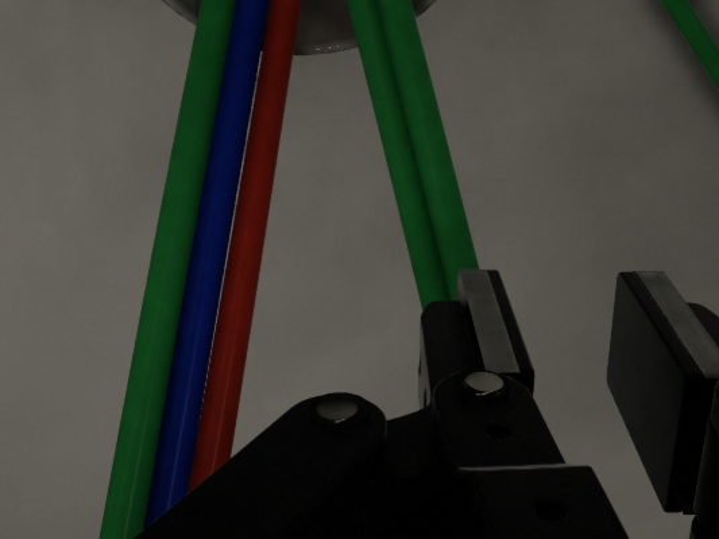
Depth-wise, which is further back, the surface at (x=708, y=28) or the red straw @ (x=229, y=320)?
It would be the surface at (x=708, y=28).
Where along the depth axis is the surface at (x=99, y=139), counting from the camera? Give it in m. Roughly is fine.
Close to 0.38 m.
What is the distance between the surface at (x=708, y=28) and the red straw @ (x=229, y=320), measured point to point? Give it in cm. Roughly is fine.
22 cm or so.
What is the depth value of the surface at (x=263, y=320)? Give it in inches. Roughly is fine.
It's roughly 17 in from the lens.
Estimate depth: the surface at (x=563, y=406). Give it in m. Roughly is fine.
Around 0.47 m.
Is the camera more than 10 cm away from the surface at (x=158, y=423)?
yes
